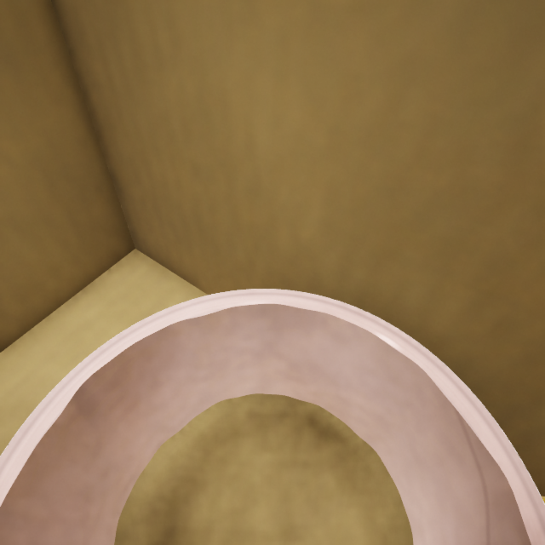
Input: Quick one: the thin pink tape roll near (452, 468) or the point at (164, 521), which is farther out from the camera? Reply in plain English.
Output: The point at (164, 521).
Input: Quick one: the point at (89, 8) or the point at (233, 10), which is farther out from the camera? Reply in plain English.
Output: The point at (89, 8).
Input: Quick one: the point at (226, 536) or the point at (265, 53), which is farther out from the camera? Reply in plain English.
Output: The point at (226, 536).
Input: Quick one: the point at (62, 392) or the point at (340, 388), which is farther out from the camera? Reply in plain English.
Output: The point at (340, 388).
